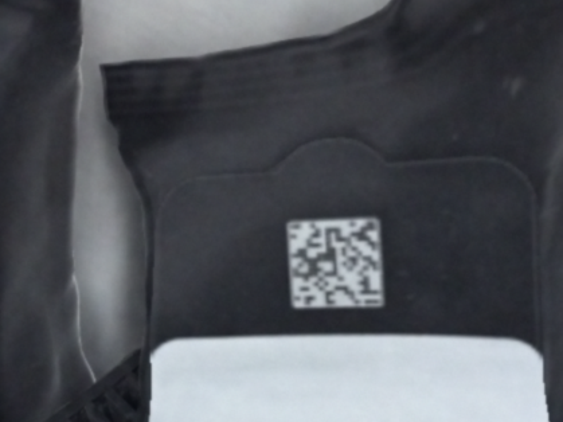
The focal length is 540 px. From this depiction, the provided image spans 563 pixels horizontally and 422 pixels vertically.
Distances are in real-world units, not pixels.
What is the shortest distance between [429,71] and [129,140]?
0.155ft

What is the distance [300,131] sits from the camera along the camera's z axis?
7.7 cm

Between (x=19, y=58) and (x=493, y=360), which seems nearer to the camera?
(x=493, y=360)

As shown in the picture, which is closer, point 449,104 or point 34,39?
point 449,104

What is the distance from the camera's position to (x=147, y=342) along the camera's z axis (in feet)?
0.28

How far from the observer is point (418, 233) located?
0.235 feet

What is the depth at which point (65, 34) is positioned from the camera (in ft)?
0.32

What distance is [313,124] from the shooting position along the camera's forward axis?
0.08 metres

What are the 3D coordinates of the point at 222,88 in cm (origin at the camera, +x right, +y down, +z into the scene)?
(-0.9, -1.8, 8.3)

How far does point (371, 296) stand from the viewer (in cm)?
7.5

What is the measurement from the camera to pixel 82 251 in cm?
12.5

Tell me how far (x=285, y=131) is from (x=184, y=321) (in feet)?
0.10

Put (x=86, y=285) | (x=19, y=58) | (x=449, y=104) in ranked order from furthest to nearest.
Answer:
(x=86, y=285) → (x=19, y=58) → (x=449, y=104)

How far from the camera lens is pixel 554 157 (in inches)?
2.62

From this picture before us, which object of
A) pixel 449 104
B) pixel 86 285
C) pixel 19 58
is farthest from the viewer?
pixel 86 285

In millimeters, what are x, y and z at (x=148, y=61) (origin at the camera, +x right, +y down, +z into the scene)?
(-21, -24, 89)

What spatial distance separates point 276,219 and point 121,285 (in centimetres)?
6.3

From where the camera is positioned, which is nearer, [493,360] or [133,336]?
[493,360]

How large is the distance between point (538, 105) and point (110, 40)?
8.3 cm

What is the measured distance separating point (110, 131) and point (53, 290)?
0.114ft

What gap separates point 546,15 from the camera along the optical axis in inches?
2.64

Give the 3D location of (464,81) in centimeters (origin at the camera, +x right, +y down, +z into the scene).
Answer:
(2.4, -1.7, 7.0)
